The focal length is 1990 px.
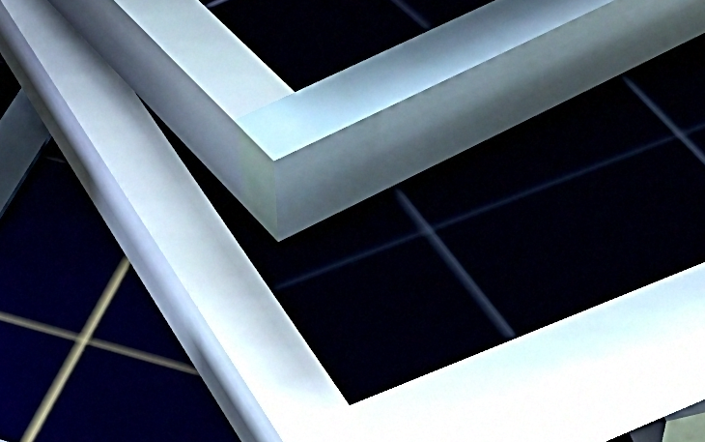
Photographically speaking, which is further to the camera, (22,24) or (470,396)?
(22,24)

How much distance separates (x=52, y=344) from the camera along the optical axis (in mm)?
281

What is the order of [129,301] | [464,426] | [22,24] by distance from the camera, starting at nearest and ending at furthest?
[464,426] < [22,24] < [129,301]

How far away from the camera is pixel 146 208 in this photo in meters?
0.240

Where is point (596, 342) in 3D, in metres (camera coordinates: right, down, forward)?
(0.027, 0.014, 0.224)

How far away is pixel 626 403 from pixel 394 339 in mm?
27

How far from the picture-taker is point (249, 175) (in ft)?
0.769

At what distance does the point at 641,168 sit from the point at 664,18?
0.072 feet

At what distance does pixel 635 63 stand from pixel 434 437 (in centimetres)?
6.7

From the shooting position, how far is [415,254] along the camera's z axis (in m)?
0.236

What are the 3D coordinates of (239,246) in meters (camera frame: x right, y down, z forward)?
(-0.013, 0.003, 0.235)

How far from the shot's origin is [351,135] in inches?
9.13

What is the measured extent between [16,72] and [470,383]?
0.091m

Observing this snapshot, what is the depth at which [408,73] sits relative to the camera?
237 mm

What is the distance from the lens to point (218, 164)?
0.791 feet

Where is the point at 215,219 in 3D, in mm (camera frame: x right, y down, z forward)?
(-16, 0, 239)

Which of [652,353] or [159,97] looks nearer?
[652,353]

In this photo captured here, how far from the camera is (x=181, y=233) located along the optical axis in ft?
0.777

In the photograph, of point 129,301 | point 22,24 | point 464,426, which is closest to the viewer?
point 464,426

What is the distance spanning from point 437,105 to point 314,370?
38 millimetres

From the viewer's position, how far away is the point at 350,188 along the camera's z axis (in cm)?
23.7

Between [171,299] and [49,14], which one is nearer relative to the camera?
[171,299]
